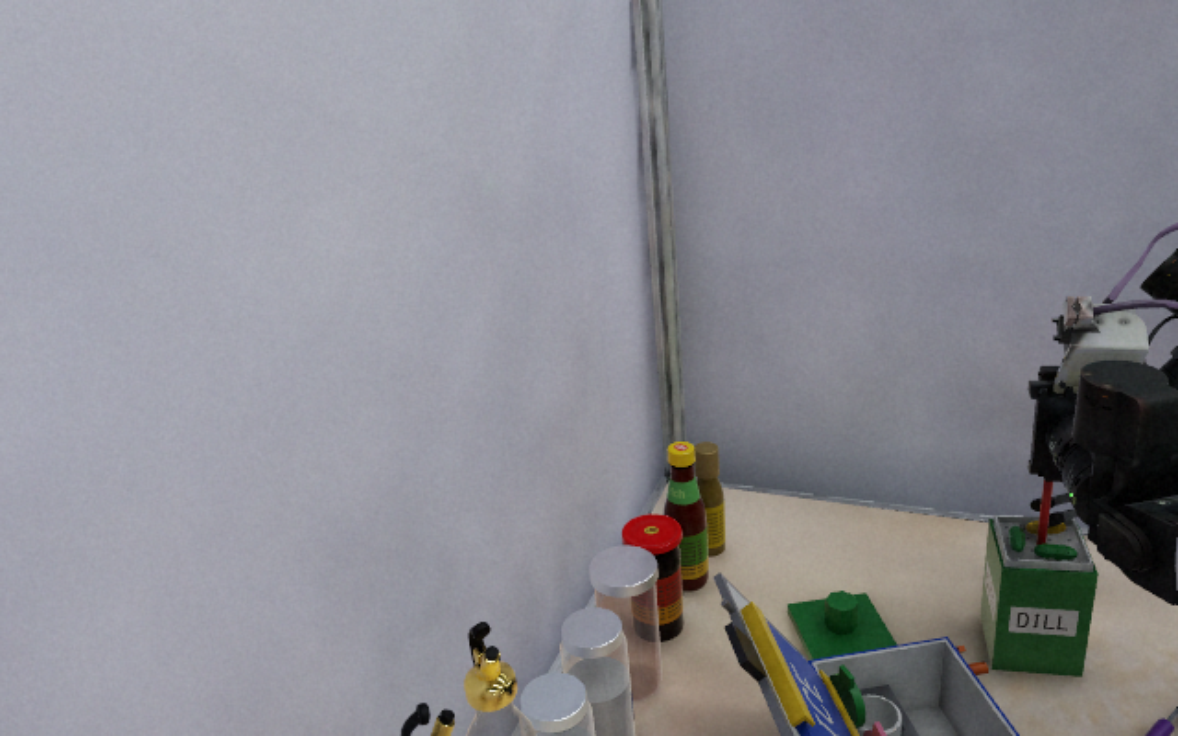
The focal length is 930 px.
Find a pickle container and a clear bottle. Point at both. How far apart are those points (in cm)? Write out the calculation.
Pickle container: at (1042, 626), depth ~ 93.0 cm
Clear bottle: at (496, 696), depth ~ 65.1 cm
Offset across the image ~ 52.2 cm
Depth offset = 93.0 - 65.1 = 27.9 cm
Straight-line distance = sqrt(offset across the image**2 + depth offset**2) = sqrt(52.2**2 + 27.9**2) = 59.2 cm
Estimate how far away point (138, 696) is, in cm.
52.0
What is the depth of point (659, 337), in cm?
132.4
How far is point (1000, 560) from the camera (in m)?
0.924
